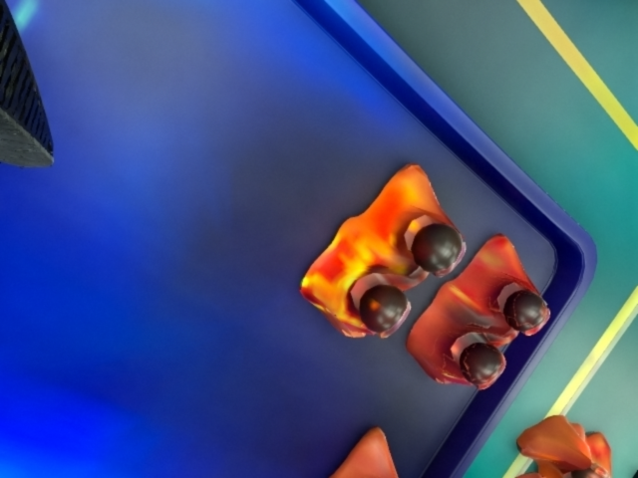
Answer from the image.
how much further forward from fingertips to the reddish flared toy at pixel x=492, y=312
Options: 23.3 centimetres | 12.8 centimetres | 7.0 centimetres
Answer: 12.8 centimetres
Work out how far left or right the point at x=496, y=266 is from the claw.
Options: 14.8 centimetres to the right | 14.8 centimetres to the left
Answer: 14.8 centimetres to the right
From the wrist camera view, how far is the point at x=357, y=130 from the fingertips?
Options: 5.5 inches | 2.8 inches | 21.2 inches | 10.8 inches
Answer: 5.5 inches
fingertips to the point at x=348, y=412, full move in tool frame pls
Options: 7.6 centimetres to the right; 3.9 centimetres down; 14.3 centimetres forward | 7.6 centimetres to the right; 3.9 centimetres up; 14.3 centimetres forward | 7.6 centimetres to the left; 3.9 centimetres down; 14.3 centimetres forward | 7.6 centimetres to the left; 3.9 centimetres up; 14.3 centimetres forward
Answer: 7.6 centimetres to the right; 3.9 centimetres down; 14.3 centimetres forward
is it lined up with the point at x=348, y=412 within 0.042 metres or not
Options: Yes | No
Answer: No
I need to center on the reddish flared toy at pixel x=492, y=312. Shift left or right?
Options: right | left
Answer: right
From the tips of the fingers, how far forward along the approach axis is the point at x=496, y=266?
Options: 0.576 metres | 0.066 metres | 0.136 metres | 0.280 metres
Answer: 0.136 metres
